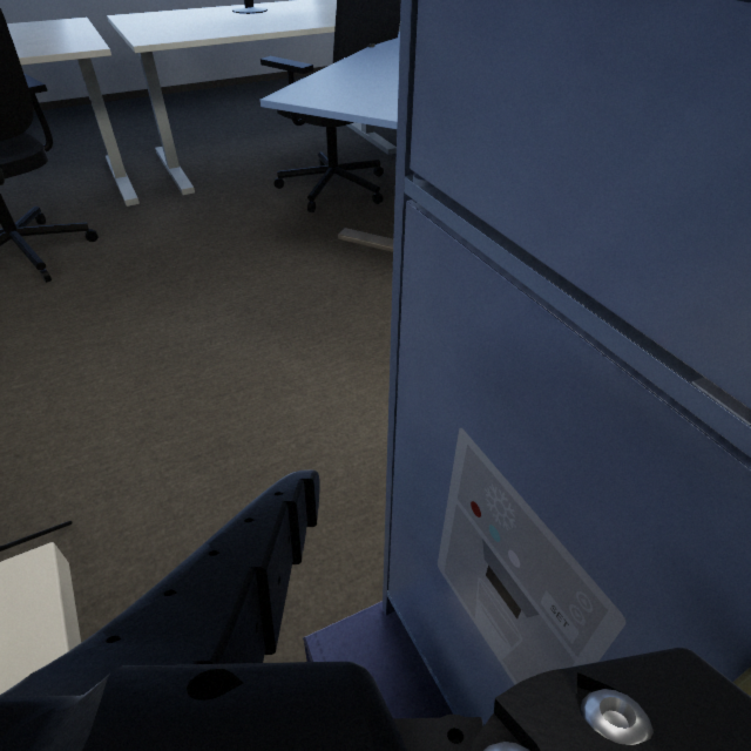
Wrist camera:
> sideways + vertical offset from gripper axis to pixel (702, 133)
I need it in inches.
3.1 in right, then 2.9 in up
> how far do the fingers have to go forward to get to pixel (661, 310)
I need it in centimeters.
approx. 5.6 cm
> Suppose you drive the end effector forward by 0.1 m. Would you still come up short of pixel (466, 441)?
yep
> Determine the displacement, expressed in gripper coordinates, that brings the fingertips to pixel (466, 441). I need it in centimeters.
4.8 cm right, then 7.5 cm down, then 16.5 cm forward
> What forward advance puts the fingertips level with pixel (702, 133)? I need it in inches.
approx. 1.8 in
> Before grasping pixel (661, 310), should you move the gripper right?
yep
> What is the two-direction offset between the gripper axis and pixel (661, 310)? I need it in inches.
3.3 in right, then 1.0 in up
